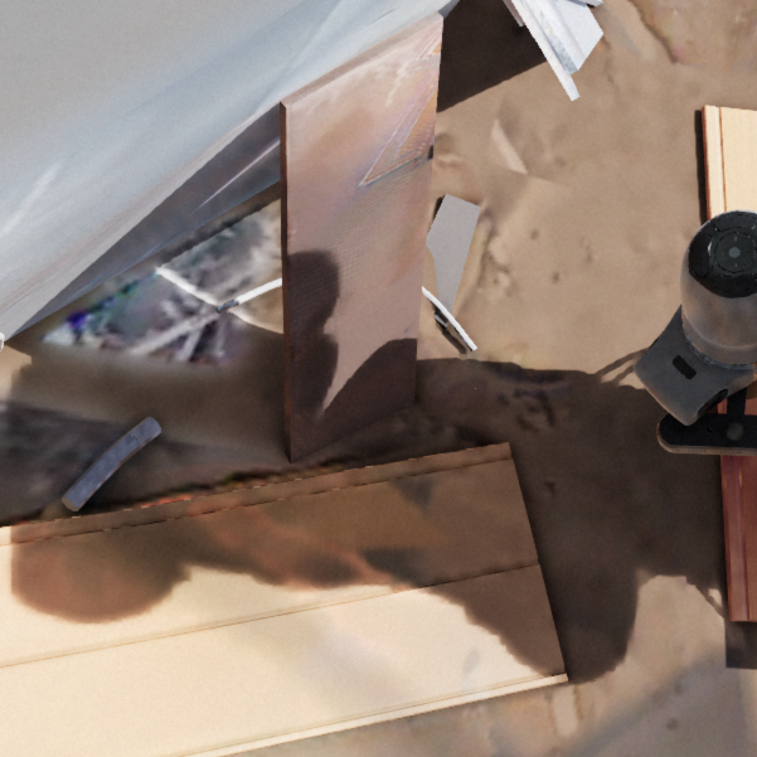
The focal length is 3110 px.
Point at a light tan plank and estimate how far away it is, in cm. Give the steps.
Position in the image: (273, 625)
Endpoints: (229, 491), (284, 742)
Span in pixels = √((284 − 229)² + (742 − 491)²) = 257 px
Physical span ≈ 20.1 cm
Distance = focal length × physical span ÷ span in pixels = 3110 × 20.1 ÷ 257 = 243.2 cm
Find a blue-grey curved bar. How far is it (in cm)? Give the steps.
Position in the image: (126, 450)
Endpoints: (65, 505), (155, 420)
Span in pixels = √((155 − 65)² + (505 − 420)²) = 124 px
Physical span ≈ 9.9 cm
Distance = focal length × physical span ÷ span in pixels = 3110 × 9.9 ÷ 124 = 248.3 cm
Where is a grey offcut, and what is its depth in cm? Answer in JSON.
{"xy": [452, 224], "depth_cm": 256.9}
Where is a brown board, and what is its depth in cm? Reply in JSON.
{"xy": [375, 164], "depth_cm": 230.4}
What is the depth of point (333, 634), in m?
2.44
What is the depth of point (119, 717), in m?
2.35
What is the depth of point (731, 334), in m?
2.33
